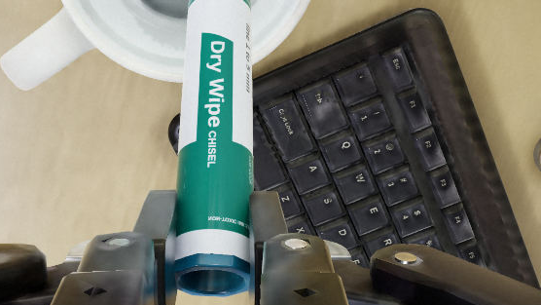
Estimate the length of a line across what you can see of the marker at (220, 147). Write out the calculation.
Physical size ≈ 1.8 cm
Edge pixels: (178, 147), (252, 148)
Apparent size = sqrt((252 - 178)^2 + (148 - 147)^2) = 74 px
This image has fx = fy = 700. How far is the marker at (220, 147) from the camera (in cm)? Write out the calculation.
Depth = focal length * physical size / apparent size = 700 * 1.8 / 74 = 17.0 cm
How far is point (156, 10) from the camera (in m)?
0.317
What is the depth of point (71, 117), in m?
0.354
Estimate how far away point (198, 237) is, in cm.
15.2
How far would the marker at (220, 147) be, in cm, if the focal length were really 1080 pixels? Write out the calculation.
Depth = focal length * physical size / apparent size = 1080 * 1.8 / 74 = 26.3 cm
